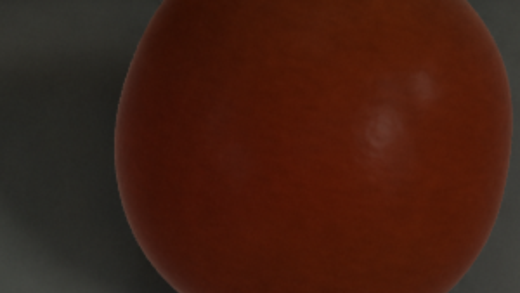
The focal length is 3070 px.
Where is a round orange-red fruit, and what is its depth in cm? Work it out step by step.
Location: (222, 106)
Edges: (116, 171), (507, 171)
Size in pixels = 507 - 116 = 391 px
Real size ≈ 7.3 cm
Distance = focal length · real size / size in pixels = 3070 · 7.3 / 391 = 57.3 cm
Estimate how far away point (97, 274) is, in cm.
61.8
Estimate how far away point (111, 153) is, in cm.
62.6
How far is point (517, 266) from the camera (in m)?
0.621
